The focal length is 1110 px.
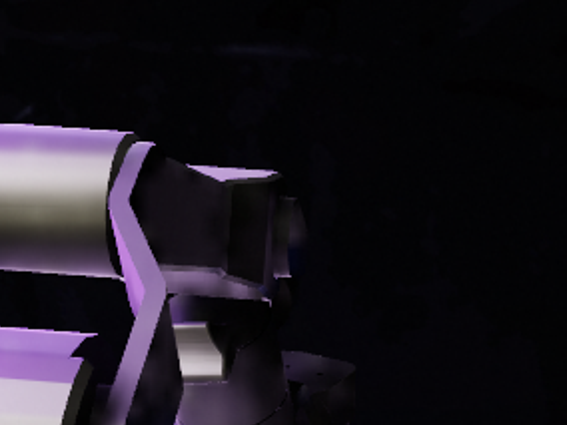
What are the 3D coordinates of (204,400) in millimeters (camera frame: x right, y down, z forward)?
(-36, 87, 512)

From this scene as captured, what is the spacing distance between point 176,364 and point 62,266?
0.162 ft

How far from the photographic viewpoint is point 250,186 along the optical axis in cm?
45.0

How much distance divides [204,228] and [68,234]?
0.11 meters

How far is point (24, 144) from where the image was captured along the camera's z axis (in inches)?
11.82

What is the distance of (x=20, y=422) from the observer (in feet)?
0.73

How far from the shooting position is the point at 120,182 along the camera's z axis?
29.1cm

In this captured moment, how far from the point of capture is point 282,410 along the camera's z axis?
0.54 m

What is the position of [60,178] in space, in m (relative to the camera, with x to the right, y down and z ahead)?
(-0.056, -0.008, 0.294)

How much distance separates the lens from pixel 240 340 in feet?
1.64

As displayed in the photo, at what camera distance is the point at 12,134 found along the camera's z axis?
0.997 feet

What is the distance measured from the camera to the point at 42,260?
302 mm

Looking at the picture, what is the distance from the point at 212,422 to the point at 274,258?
9.4 cm

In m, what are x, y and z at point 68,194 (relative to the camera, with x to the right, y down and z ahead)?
(-0.054, -0.004, 0.293)

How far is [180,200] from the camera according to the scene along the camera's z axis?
1.181ft
